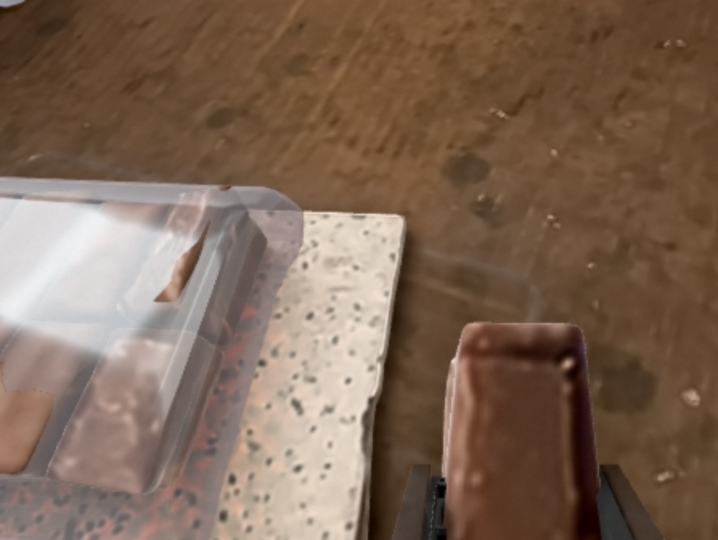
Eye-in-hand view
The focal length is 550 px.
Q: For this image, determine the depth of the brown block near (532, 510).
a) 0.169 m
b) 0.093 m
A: b
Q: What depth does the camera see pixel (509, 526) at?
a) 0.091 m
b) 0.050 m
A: a
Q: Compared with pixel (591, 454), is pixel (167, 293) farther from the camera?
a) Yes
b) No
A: a
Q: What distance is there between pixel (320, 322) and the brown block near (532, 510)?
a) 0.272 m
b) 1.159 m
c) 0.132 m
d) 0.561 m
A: c
